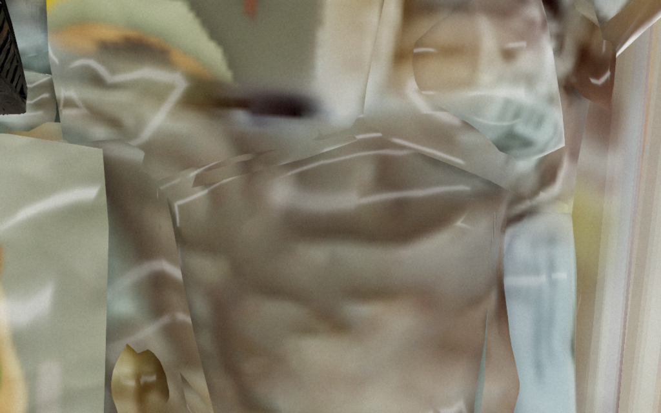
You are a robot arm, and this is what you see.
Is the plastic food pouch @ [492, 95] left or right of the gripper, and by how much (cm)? Right by 12.2 cm
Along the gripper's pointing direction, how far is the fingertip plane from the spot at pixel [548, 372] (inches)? Around 1.9 in
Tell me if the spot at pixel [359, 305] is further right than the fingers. Yes
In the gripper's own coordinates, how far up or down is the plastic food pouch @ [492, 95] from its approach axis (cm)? Up by 5.8 cm
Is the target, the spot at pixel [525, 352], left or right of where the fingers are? Right
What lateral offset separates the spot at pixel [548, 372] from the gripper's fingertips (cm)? Right by 14.1 cm
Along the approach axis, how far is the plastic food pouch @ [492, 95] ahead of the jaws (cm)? Around 1.3 cm
